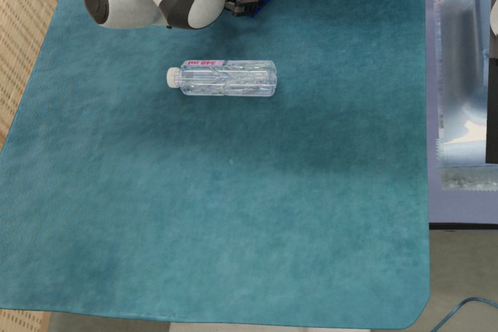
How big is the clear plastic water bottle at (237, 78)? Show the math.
Physical size ≈ 17.2 cm
Edges: (173, 78), (276, 78)
Size in pixels = 276 - 173 = 103 px
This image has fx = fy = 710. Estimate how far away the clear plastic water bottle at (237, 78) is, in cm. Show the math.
Distance = focal length × physical size / size in pixels = 710 × 17.2 / 103 = 118.6 cm
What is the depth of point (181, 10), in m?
0.96
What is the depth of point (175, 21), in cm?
97.4
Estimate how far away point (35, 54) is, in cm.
184.0
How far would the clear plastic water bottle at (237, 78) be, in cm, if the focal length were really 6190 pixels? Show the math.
Distance = focal length × physical size / size in pixels = 6190 × 17.2 / 103 = 1033.7 cm
